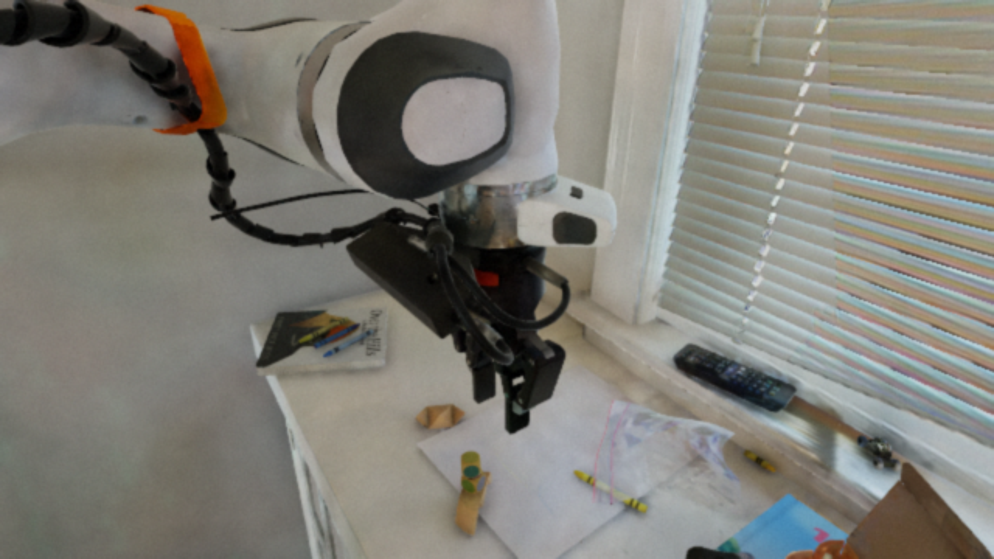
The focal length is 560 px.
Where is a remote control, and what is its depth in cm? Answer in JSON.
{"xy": [754, 390], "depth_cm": 64.0}
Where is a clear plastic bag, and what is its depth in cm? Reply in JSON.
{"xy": [667, 447], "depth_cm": 59.3}
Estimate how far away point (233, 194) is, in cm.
84.3
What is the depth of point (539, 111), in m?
0.355
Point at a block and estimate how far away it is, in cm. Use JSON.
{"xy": [449, 420], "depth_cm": 70.7}
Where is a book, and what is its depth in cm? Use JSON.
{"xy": [284, 345], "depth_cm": 84.3}
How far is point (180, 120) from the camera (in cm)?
32.4
